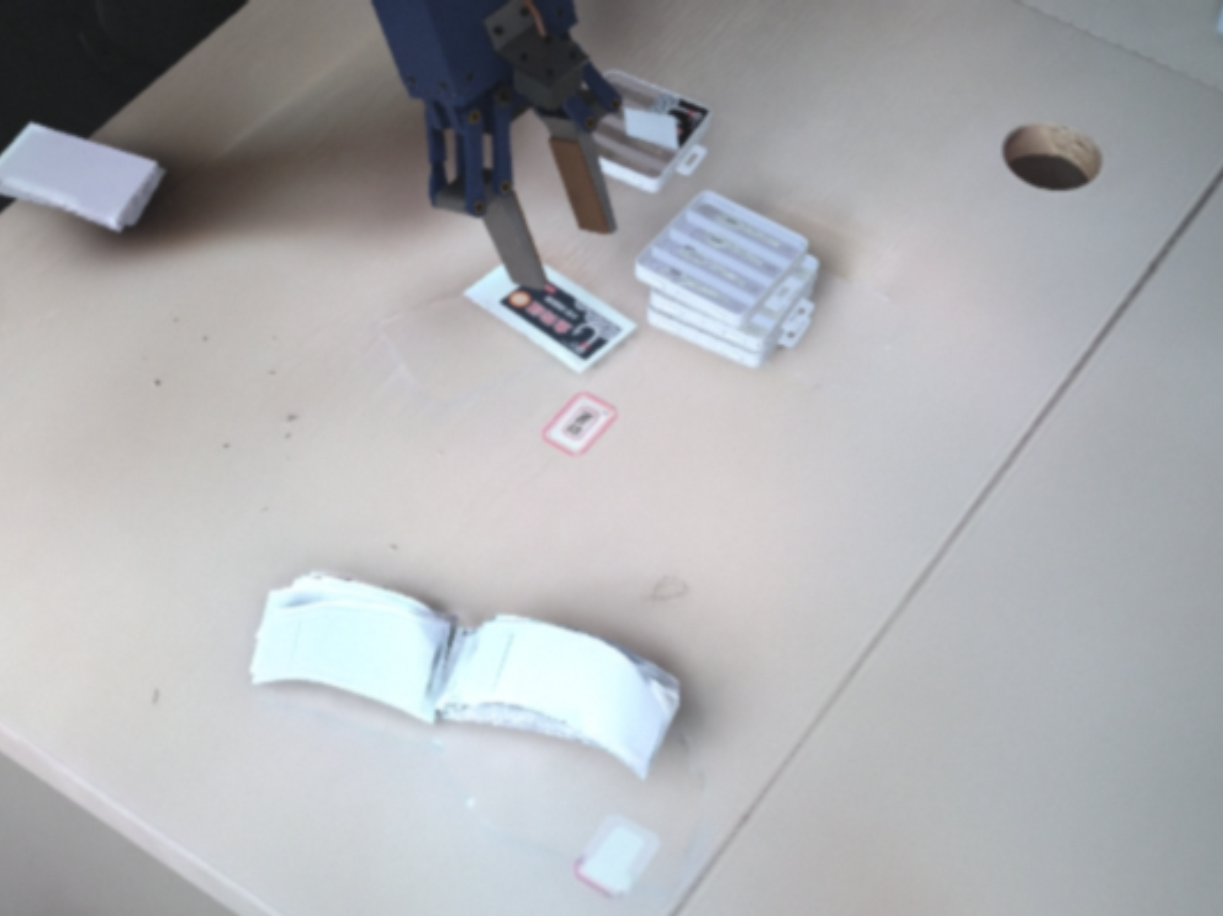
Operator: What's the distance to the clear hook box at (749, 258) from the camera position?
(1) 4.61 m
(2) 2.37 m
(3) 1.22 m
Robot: (3)
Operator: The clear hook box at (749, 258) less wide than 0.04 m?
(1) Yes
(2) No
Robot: (2)
